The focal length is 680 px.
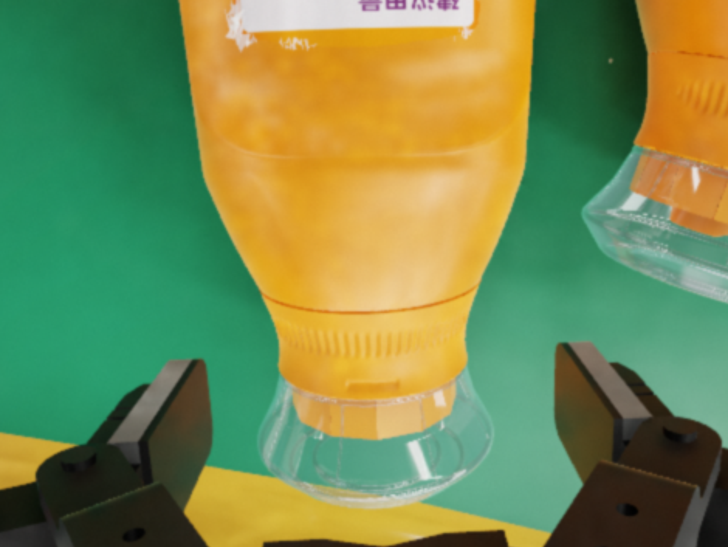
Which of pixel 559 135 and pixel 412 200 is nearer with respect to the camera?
pixel 412 200

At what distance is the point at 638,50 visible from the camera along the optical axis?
19.2 centimetres

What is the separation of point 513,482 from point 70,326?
15.2cm

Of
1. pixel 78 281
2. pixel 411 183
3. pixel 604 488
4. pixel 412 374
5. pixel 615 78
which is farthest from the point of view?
pixel 78 281

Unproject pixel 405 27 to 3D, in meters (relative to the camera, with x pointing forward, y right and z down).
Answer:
(0.135, 0.008, -0.050)

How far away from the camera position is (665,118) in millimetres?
159

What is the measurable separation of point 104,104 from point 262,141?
87mm

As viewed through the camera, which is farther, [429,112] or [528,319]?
[528,319]

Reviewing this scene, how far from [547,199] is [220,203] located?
0.337 feet

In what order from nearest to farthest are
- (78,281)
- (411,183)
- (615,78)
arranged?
(411,183), (615,78), (78,281)

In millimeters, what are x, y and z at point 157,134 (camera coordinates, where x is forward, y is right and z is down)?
(202, -61, -41)

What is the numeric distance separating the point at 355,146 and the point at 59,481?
7.5 centimetres

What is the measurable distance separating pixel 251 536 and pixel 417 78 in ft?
0.549

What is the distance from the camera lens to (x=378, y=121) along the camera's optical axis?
135 mm

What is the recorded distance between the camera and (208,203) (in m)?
0.207

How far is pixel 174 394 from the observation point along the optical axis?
131 millimetres

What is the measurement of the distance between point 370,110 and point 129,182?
10.0 centimetres

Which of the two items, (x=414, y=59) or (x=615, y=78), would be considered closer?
(x=414, y=59)

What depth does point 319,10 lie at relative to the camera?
13.4 centimetres

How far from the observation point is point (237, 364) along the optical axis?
0.725 ft

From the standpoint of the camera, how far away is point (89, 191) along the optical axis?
0.207 meters

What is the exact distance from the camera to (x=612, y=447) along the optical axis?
0.114m

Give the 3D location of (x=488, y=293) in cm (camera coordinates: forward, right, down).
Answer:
(21.3, 3.9, 0.6)
